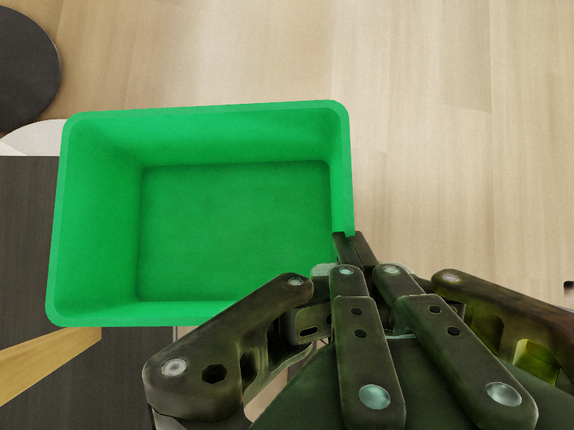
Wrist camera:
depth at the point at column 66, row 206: 17.2 cm
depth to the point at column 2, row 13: 84.7 cm
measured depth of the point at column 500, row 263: 106.8 cm
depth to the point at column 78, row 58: 89.6 cm
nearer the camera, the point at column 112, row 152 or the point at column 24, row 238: the point at column 112, row 152
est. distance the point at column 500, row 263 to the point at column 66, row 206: 117.8 cm
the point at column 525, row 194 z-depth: 112.4 cm
